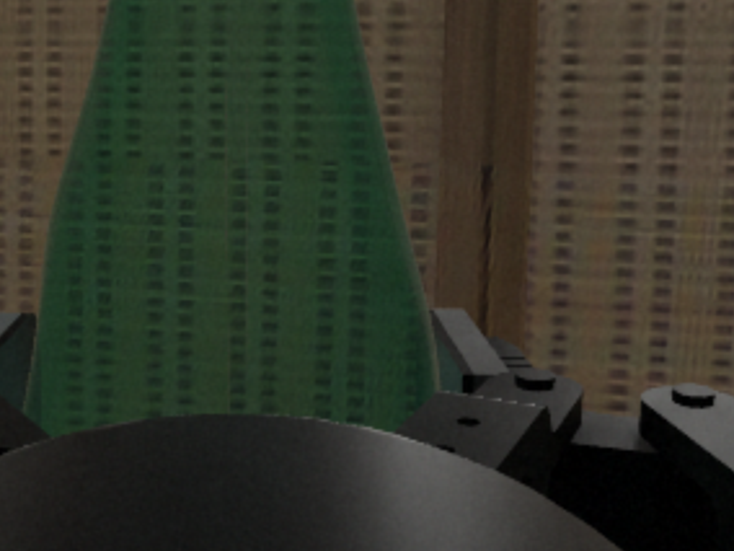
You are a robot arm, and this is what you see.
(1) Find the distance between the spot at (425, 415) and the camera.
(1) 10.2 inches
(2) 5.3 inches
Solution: 2
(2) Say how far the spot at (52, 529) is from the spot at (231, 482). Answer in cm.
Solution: 0.9 centimetres
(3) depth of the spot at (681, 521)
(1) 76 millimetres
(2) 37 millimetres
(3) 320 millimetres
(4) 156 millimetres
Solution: 4
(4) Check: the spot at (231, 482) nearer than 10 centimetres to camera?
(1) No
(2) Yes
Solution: 2
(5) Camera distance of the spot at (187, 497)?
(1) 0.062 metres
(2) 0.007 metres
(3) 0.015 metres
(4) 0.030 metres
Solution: 1
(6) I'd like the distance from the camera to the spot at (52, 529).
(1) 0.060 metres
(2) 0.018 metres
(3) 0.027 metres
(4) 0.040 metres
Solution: 1
